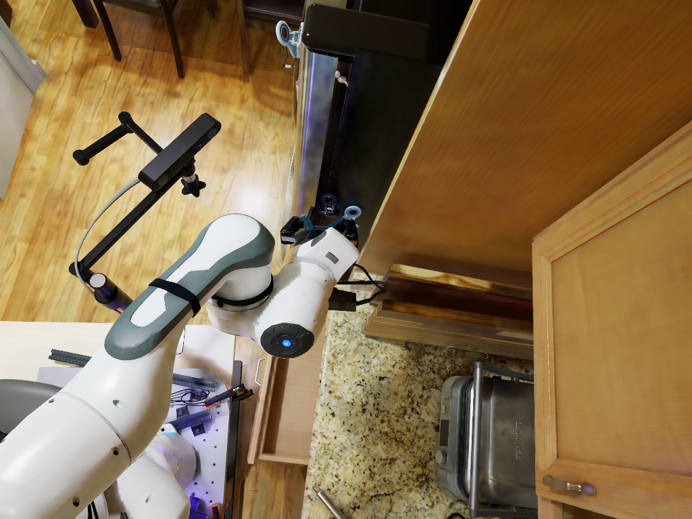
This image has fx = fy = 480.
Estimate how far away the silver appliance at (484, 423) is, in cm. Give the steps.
Physical size: about 32.7 cm
Edge pixels: (483, 363), (487, 516)
Size in the image = sqrt((487 - 483)^2 + (516 - 363)^2) = 153 px
Distance from the camera = focal length * physical size / size in the image = 480 * 32.7 / 153 = 102.6 cm
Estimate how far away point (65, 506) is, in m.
0.442
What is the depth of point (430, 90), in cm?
61.2
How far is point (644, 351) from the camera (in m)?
0.578
